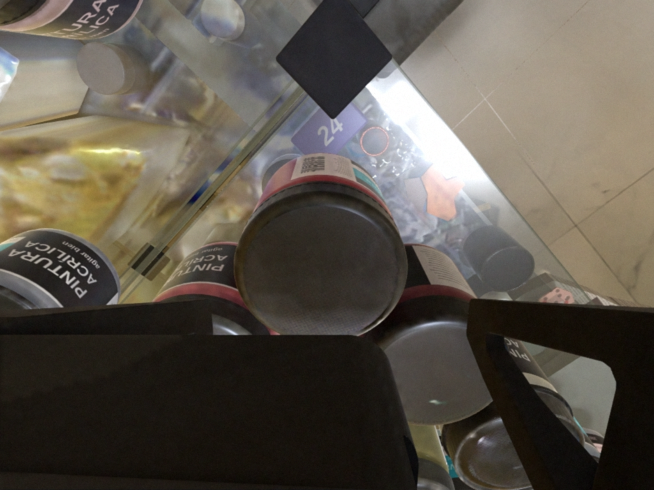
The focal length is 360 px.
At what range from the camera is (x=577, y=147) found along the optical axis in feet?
3.791

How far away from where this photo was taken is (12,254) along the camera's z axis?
17.8 cm

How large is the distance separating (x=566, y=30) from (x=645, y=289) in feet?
3.348

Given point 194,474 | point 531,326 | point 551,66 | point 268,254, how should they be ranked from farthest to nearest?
point 551,66, point 268,254, point 531,326, point 194,474

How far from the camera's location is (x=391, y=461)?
2.8 cm

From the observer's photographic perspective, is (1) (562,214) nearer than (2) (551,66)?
No

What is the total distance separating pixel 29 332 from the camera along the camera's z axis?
0.172ft

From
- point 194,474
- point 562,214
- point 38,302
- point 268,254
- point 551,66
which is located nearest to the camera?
point 194,474

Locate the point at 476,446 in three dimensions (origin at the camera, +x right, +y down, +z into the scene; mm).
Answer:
(76, 103, 185)

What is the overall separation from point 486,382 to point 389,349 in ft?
0.163

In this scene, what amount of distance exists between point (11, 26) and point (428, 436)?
280 millimetres

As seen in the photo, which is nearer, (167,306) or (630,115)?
(167,306)

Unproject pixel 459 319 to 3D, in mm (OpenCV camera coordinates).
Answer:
(55, 31, 151)

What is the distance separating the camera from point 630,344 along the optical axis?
62 mm

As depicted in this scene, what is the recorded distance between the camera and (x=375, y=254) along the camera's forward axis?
136 millimetres

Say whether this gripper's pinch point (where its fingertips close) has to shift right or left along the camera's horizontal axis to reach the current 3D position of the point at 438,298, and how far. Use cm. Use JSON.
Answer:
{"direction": "right", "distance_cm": 4.5}

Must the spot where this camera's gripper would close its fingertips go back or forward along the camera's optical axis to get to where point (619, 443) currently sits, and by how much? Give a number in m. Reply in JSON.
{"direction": "back", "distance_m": 0.063}

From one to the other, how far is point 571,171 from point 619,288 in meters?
0.556

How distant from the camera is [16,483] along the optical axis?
0.027 metres

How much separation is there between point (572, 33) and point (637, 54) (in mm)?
209

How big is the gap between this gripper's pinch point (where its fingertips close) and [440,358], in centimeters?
6.0

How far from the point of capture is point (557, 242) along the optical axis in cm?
130.2

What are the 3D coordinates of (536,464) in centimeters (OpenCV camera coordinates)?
(5.1, 5.3, 8.8)

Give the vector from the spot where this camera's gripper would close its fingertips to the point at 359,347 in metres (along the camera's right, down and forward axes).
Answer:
(-0.001, -0.013, -0.084)

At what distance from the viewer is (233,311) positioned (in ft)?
0.523

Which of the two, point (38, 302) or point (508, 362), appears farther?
point (38, 302)
